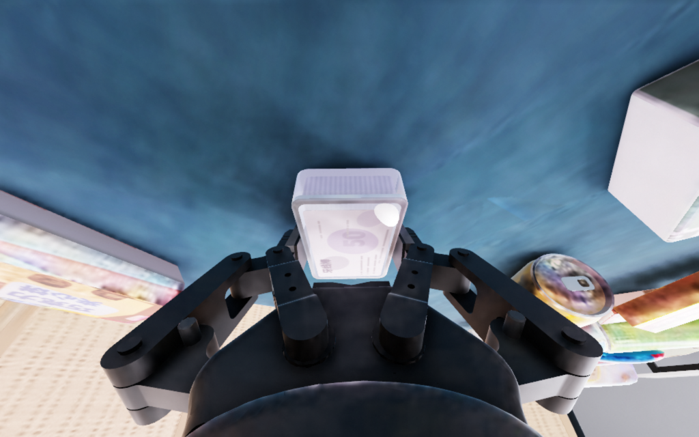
**Check whether the distance from the camera to the small plastic case at (325, 213) is below 300 mm.**
yes

**Can you measure pixel (669, 39) to the small plastic case at (325, 213) in millimetres? Leave out the unit.**
150

**How long would a straight line from pixel (539, 78) to pixel (259, 29) be in millimetres? Leave out the unit.**
112

**Checking: how far is pixel (636, 22) from my camera right now in millimetres? Leave out the unit.**
79

**What distance is pixel (539, 78) from the camera at in millimetres? Leave out the unit.**
92

**Is pixel (1, 334) more in the foreground than pixel (457, 262)?**
no

**How far does pixel (259, 29) lie from the point of view of this shot in millimetres? Leave out the unit.**
77

